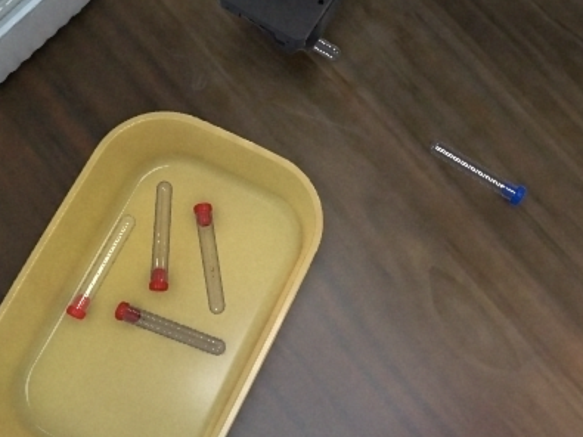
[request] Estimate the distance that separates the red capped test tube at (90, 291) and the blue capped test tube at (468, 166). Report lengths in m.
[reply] 0.292 metres
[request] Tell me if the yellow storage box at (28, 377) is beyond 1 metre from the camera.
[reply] No
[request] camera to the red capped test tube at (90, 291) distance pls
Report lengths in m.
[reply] 0.515 metres
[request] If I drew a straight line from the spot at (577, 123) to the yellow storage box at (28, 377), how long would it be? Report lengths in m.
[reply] 0.454 metres
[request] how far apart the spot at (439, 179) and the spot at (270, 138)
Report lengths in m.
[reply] 0.134 metres
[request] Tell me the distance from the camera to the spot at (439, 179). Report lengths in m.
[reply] 0.548 metres
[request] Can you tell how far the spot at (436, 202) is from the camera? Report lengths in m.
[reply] 0.544 metres
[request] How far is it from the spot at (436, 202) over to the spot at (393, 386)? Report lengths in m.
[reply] 0.140 metres
